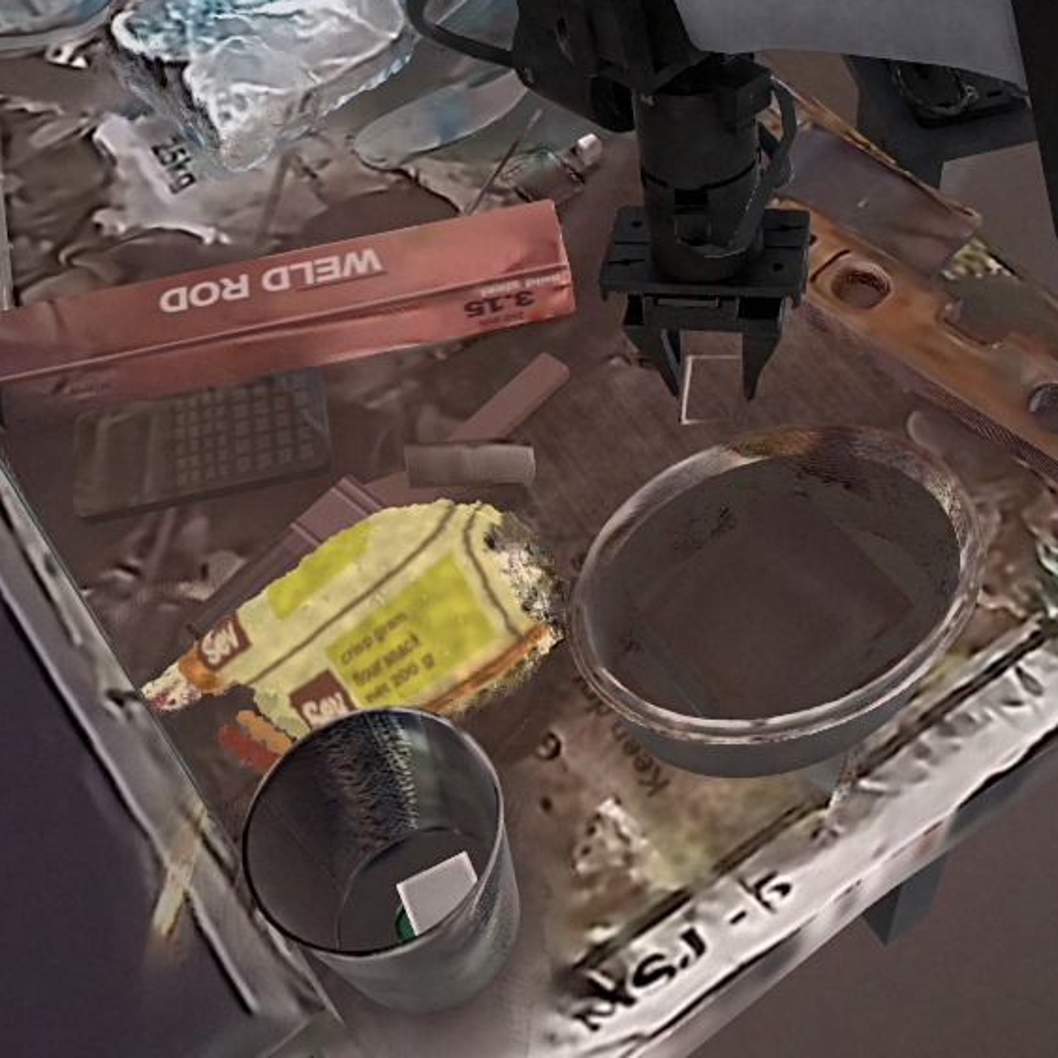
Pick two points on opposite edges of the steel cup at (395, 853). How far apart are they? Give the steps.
Physical span ≈ 10.4 cm
Edges: (320, 960), (476, 740)
Span in pixels = sqrt((476 - 320)^2 + (960 - 740)^2) = 270 px
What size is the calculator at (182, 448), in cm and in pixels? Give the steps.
Physical span ≈ 14.9 cm
Edges: (73, 471), (328, 418)
Span in pixels = sqrt((328 - 73)^2 + (471 - 418)^2) = 260 px
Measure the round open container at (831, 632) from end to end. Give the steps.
Physical span ≈ 20.6 cm
Edges: (620, 721), (942, 460)
Span in pixels = sqrt((942 - 620)^2 + (721 - 460)^2) = 414 px
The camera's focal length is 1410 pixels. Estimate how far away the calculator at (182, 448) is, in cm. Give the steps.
Depth = focal length * physical span / span in pixels = 1410 * 14.9 / 260 = 80.8 cm
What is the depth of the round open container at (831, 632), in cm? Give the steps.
Depth = focal length * physical span / span in pixels = 1410 * 20.6 / 414 = 70.2 cm
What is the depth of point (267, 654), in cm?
69.7
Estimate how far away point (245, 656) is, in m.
0.70
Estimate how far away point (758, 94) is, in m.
0.62
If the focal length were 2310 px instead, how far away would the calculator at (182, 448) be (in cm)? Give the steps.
Depth = focal length * physical span / span in pixels = 2310 * 14.9 / 260 = 132.4 cm
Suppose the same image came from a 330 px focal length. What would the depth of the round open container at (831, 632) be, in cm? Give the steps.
Depth = focal length * physical span / span in pixels = 330 * 20.6 / 414 = 16.4 cm
